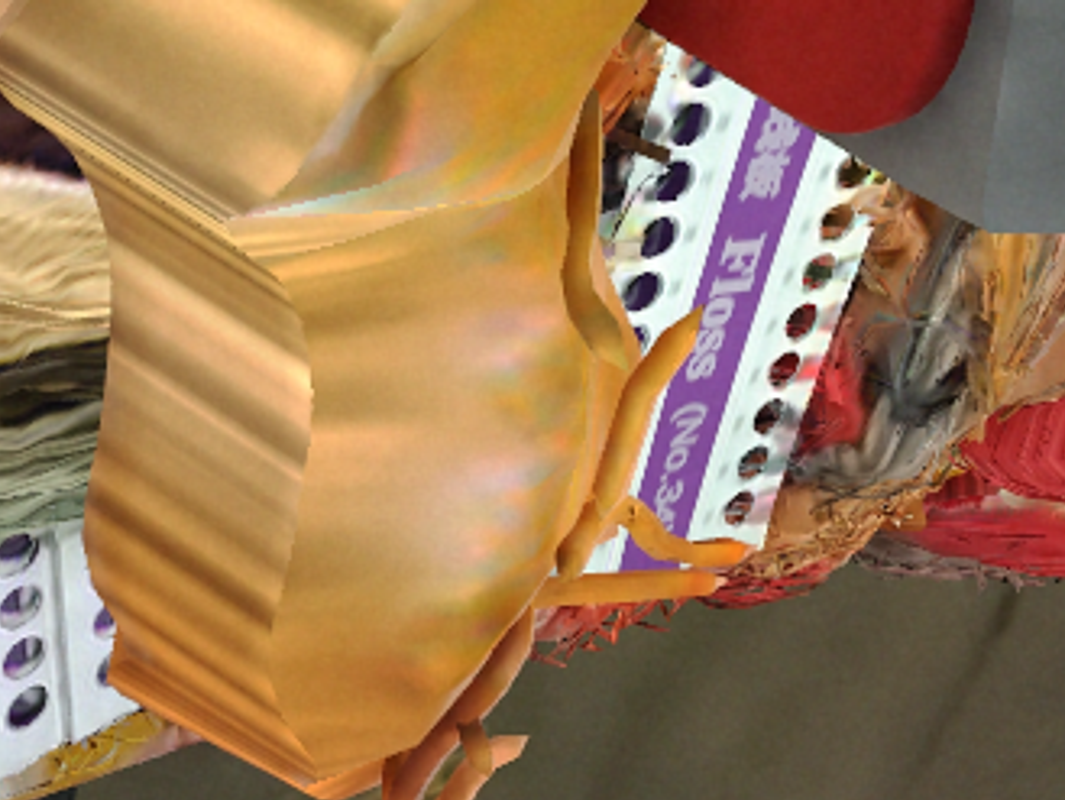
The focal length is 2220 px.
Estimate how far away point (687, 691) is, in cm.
174.8
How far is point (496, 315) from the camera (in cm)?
13.1
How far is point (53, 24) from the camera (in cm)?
9.8
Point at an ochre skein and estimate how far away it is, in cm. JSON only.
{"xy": [286, 361], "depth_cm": 12.8}
